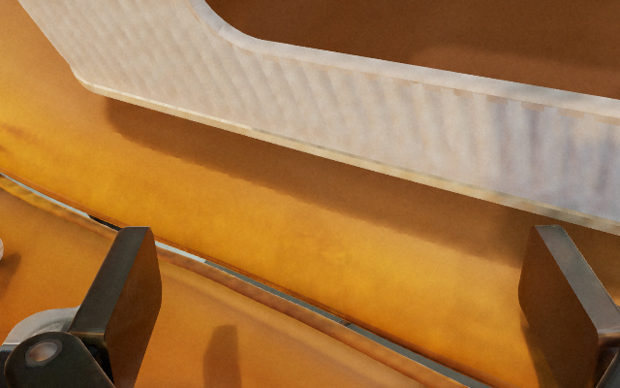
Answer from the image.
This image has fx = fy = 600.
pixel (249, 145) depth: 21.2cm
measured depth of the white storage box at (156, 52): 15.8cm
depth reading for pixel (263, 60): 13.6cm
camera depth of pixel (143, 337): 12.9cm
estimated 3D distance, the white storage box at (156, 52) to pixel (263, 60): 3.8cm
